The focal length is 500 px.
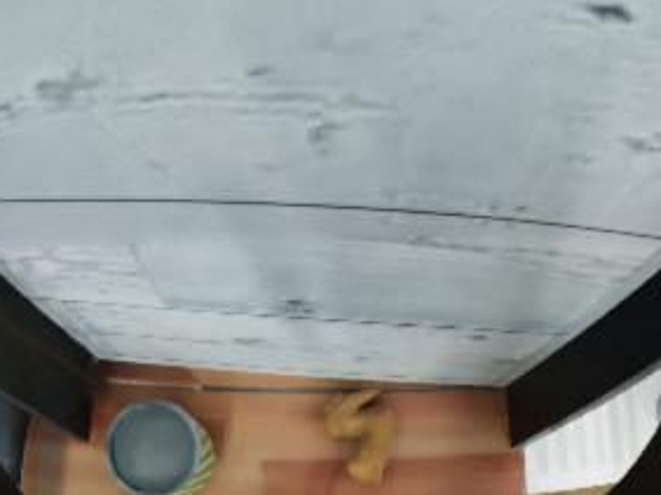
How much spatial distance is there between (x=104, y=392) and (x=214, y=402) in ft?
0.30

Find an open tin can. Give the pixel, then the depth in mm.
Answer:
[158,430], 303 mm

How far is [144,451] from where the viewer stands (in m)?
0.29

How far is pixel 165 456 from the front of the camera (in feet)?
0.97

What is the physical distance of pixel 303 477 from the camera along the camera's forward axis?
0.34m

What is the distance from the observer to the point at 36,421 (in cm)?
34.3

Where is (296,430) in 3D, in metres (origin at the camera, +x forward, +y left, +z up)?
(0.356, 0.024, -0.136)

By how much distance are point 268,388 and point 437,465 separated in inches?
5.62

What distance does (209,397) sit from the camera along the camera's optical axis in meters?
0.36

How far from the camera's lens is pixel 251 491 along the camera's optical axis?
0.33m

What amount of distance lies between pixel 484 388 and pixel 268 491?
0.610 feet

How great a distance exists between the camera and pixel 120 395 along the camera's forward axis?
36.1 cm

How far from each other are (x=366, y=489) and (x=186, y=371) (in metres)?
0.17

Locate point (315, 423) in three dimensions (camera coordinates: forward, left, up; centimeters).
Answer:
(36.0, 1.0, -13.1)

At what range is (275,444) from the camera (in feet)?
1.15
